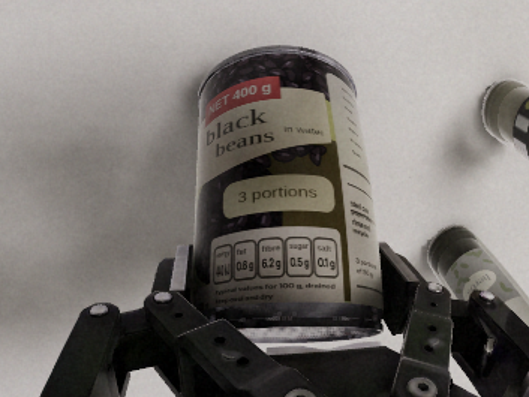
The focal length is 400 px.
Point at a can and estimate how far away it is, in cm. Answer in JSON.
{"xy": [298, 250], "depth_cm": 11.8}
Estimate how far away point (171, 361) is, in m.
0.120
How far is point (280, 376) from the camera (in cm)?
7.6
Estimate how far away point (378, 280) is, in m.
0.129
